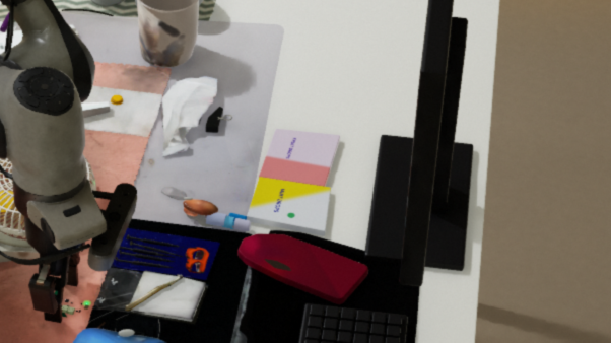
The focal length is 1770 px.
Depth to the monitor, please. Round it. Approximately 7 ft
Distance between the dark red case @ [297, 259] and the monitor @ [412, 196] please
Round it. Approximately 1 ft
